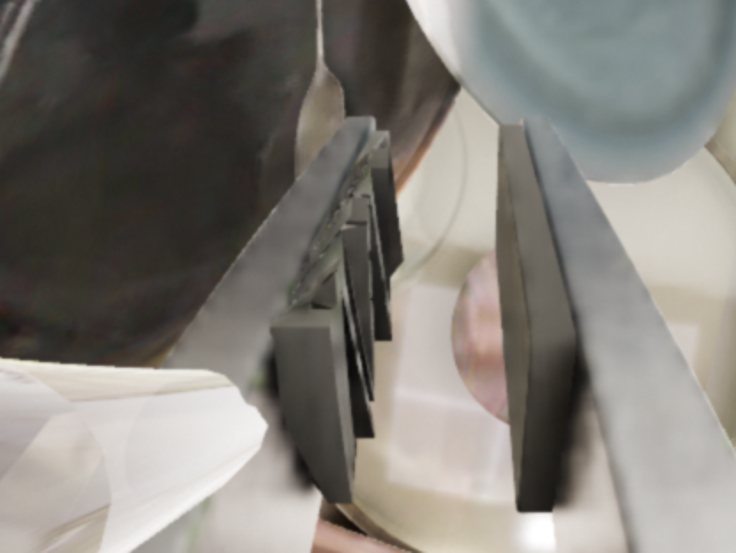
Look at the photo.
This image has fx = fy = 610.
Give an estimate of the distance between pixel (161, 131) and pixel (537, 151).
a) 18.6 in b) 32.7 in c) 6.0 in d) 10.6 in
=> c)
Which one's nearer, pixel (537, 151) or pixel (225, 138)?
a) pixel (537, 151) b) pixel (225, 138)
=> a)
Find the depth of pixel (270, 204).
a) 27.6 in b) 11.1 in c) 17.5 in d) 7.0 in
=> d)
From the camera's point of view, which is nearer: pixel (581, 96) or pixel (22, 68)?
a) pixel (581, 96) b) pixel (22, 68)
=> a)
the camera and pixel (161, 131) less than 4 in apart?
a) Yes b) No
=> b)
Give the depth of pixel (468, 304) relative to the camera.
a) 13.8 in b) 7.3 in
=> b)
